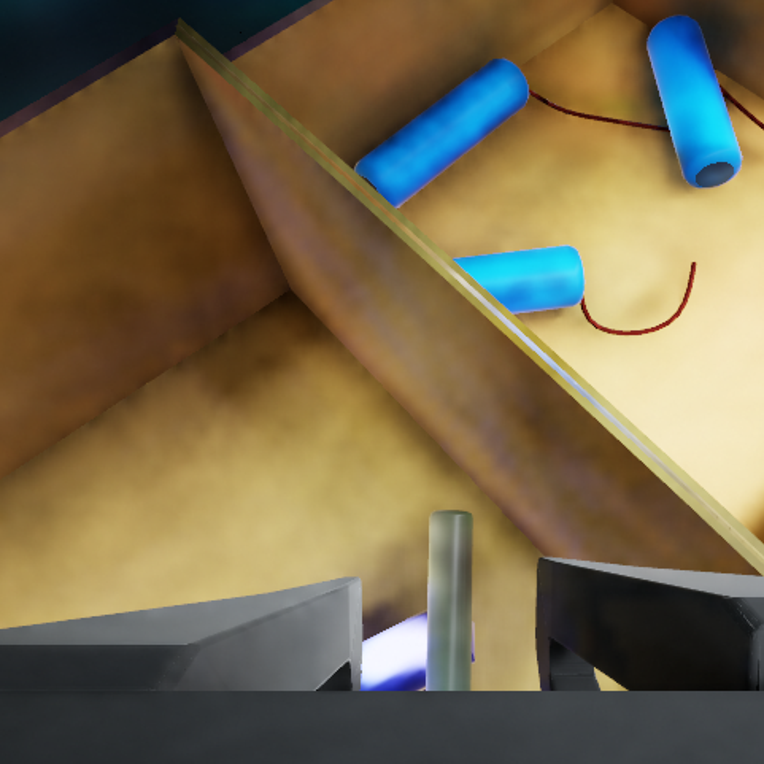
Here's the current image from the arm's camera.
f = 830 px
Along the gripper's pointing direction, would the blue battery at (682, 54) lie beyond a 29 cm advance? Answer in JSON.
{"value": false}
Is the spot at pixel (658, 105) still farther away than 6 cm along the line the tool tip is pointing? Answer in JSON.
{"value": true}
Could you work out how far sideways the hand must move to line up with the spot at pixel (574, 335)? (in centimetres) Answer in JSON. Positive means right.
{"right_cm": 3.3}
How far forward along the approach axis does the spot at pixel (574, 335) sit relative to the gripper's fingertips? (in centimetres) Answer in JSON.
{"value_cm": 9.6}
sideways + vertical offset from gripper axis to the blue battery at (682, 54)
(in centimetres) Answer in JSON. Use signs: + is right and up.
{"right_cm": 6.7, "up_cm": 10.4}
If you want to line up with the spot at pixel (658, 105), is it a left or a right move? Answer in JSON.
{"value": "right"}
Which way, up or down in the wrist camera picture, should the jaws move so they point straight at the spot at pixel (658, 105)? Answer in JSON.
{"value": "up"}
